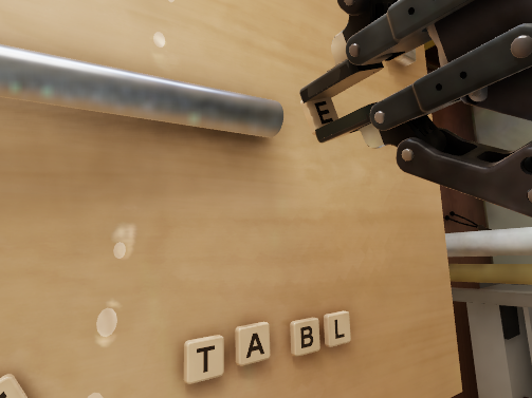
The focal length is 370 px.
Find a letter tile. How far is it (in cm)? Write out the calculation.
Location: (308, 329)
Edges: (304, 319), (305, 354)
Apparent size = sqrt((305 - 304)^2 + (354 - 319)^2) = 35 px
Real size ≈ 2.0 cm
Distance from the camera = focal length * real size / apparent size = 370 * 2.0 / 35 = 21.1 cm
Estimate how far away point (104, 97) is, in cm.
15.3
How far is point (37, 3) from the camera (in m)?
0.163
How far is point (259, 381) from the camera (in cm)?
19.8
